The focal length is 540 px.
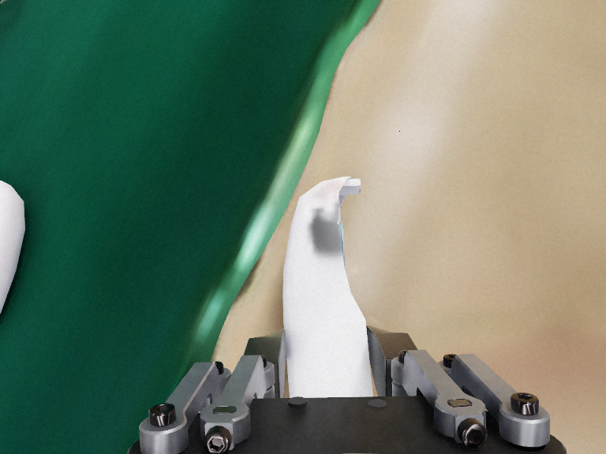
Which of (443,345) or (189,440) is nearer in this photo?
(189,440)

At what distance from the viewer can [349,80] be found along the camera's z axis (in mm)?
298

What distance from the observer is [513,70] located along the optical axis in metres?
0.30

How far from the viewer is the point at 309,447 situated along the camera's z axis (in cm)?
11.5

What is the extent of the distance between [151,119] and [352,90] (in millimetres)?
114

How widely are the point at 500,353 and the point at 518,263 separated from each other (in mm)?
46

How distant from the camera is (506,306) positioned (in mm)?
271

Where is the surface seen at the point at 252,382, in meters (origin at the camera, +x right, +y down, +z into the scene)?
(-0.013, 0.040, 0.138)

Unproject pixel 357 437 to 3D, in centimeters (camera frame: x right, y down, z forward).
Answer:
(1.2, 4.6, 11.9)

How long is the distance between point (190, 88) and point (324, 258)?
0.15 m

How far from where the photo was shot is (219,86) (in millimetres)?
309

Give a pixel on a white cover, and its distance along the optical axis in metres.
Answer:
(331, 337), 0.212 metres

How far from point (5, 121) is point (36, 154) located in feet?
0.09

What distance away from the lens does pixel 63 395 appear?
277 millimetres

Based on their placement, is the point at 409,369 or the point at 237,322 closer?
the point at 409,369

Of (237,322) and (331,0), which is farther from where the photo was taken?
(331,0)

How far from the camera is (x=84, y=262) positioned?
0.29 metres

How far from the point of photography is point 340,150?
290 millimetres
